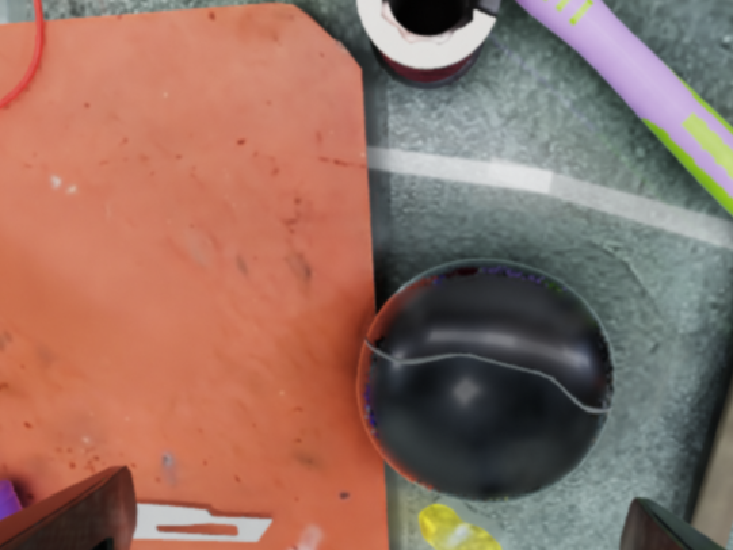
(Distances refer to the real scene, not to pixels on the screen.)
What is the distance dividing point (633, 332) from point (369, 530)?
0.099 metres

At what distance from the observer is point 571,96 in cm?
13.7

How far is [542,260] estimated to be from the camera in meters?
0.145

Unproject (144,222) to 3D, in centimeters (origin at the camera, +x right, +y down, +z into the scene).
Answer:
(-6.0, -1.4, 14.1)

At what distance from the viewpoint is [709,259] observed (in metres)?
0.140

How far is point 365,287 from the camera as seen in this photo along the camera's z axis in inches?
5.43

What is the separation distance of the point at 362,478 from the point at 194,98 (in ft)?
0.379

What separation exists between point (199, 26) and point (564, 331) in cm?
11.8

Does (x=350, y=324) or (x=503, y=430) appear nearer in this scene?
(x=503, y=430)

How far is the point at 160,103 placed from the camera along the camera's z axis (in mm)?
135

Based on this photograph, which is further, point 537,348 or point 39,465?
point 39,465

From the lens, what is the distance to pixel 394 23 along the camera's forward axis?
0.350 ft

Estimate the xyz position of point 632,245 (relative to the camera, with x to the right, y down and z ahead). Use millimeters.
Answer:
(78, -8, 141)

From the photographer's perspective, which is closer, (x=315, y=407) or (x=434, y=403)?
(x=434, y=403)

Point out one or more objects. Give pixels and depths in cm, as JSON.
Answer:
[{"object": "glossy black disc", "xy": [492, 347], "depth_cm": 11.3}, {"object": "scalpel blade", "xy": [189, 514], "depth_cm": 15.3}]

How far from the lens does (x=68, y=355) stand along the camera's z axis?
151mm

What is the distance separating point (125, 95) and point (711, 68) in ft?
0.515

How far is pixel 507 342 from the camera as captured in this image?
113 millimetres
